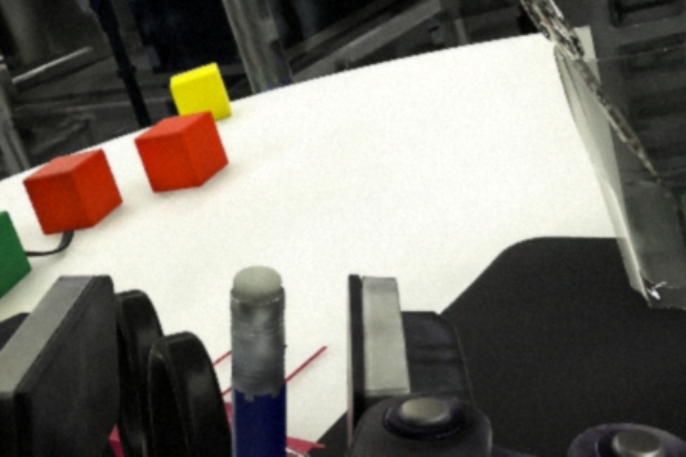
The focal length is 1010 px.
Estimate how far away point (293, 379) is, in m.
0.475
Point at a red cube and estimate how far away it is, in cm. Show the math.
Position in the image: (192, 164)
Opposite edges: (142, 166), (220, 139)
Span in pixels = √((220 - 142)² + (166 - 139)²) = 83 px
Physical span ≈ 6.8 cm
Depth = focal length · physical span / span in pixels = 1010 · 6.8 / 83 = 82.7 cm
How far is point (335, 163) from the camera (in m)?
0.774
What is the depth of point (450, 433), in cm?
9.1
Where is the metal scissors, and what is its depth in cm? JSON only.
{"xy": [568, 40], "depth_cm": 41.6}
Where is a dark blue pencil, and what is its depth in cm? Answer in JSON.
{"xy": [253, 394], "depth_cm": 13.4}
